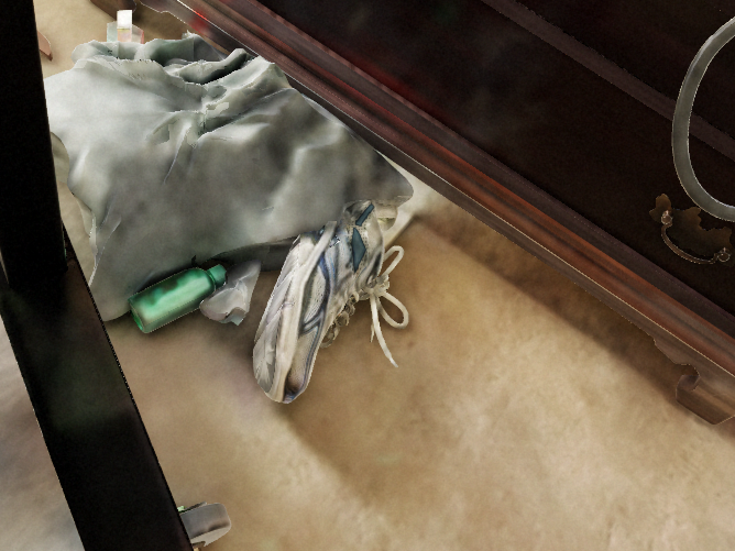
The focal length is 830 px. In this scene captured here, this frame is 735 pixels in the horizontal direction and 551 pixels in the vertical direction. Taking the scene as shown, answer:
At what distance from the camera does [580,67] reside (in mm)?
723

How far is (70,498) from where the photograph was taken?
622 mm

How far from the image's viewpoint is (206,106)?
0.795 metres

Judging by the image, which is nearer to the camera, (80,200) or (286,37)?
(80,200)

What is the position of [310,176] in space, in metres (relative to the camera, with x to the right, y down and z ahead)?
(-0.056, -0.098, 0.811)

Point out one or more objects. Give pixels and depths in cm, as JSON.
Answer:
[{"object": "grey cloth", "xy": [267, 154], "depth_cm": 80.8}, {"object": "sneaker", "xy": [335, 264], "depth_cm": 81.1}, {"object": "green bottle", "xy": [179, 302], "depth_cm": 82.8}]

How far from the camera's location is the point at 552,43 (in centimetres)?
71.4

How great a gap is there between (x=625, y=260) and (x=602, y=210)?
0.061m

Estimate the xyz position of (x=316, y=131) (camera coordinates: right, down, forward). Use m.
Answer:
(-0.051, -0.144, 0.822)

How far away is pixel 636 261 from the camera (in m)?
0.840

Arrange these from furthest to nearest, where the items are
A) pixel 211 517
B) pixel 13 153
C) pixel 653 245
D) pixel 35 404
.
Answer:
pixel 653 245, pixel 211 517, pixel 35 404, pixel 13 153

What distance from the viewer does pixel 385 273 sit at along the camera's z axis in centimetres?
88.3

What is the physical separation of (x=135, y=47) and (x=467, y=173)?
14.56 inches

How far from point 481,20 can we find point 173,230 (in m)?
0.362

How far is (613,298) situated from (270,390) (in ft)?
1.230

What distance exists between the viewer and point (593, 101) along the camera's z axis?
29.16 inches

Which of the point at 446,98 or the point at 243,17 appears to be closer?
the point at 446,98

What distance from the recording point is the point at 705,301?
2.724 ft
